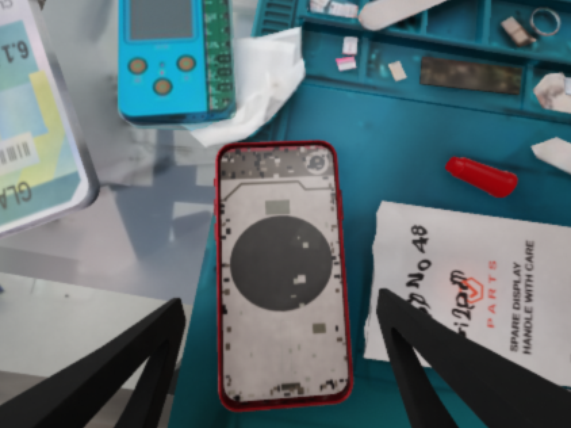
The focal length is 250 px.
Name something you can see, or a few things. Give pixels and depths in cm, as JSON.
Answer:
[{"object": "dark brown strip", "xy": [495, 81], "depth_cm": 15.3}, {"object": "white crumpled tissue", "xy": [278, 54], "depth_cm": 14.7}]

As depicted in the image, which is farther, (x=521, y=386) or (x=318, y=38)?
(x=318, y=38)

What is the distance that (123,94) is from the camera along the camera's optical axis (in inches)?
5.74

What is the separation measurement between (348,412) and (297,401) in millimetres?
31

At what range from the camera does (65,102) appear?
0.481ft

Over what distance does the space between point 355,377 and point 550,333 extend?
114 mm

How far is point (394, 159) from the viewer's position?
0.152 metres

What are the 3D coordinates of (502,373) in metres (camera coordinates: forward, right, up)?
(0.054, 0.047, -0.034)

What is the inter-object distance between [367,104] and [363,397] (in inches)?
6.82

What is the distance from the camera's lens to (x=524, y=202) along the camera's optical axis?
5.91 inches

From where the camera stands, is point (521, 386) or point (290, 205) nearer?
point (521, 386)

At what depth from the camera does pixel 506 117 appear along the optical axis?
154mm

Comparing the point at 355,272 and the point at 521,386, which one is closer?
the point at 521,386

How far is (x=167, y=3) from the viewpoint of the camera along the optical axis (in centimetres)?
15.0

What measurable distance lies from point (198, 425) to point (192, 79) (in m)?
0.194

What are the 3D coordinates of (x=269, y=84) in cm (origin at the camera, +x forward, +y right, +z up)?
(14.7, -0.9, 7.9)

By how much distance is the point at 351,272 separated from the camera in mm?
147

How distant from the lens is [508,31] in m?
0.156
